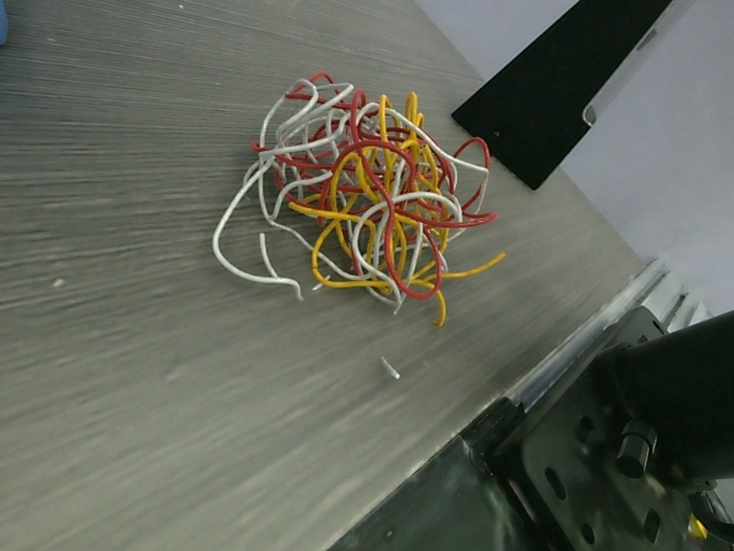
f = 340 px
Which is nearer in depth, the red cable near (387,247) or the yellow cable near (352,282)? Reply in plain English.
Of the yellow cable near (352,282) and the red cable near (387,247), the one nearer the lens is the red cable.

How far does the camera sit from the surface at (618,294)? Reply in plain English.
In this image, the depth of the surface at (618,294) is roughly 30.0 centimeters.

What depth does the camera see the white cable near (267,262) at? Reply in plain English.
The range from the camera to the white cable near (267,262) is 14.1 centimeters.

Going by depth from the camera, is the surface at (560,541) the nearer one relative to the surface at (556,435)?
Yep

